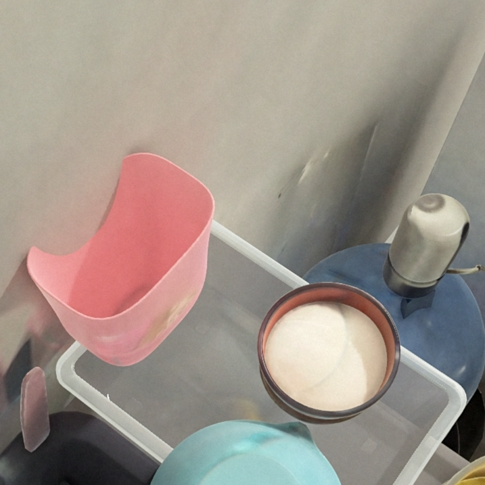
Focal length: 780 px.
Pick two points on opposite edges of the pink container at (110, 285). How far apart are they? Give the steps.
Real span: about 15.0 cm
Edge pixels: (64, 326), (207, 188)
Span in the image = sqrt((207 - 64)^2 + (326 - 188)^2) = 199 px
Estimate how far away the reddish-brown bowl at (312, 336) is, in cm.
64.4
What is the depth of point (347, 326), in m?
0.677
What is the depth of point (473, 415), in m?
1.458
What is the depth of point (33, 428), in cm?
61.4
